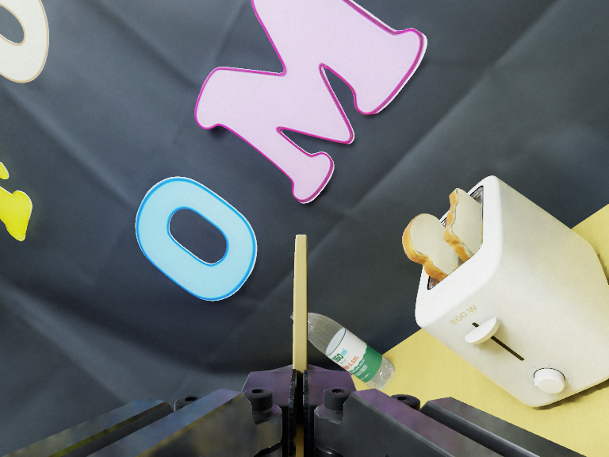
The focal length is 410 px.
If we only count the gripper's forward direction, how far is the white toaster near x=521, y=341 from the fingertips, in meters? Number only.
0.245
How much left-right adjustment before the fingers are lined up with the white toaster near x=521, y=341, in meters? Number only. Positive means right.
0.211
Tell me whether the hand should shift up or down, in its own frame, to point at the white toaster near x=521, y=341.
down
